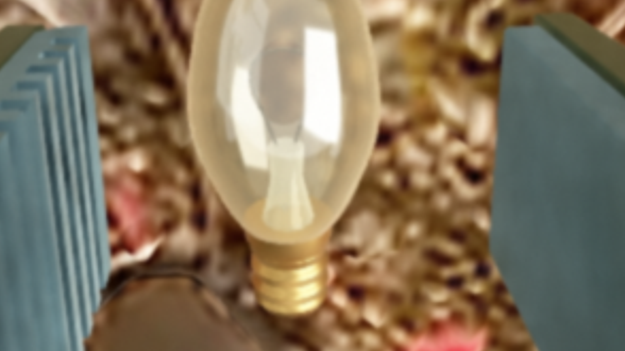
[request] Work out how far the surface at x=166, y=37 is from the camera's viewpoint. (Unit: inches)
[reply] Maybe 4.1in.
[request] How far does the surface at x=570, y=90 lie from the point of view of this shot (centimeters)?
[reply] 6.2cm or so.
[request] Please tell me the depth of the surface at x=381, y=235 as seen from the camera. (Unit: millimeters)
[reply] 113mm from the camera.
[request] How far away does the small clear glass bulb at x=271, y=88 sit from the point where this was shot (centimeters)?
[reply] Close to 8.5cm.
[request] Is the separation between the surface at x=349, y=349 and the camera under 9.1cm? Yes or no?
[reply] No.
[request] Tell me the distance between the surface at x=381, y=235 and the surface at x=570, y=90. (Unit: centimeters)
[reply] Somewhere around 5.4cm.
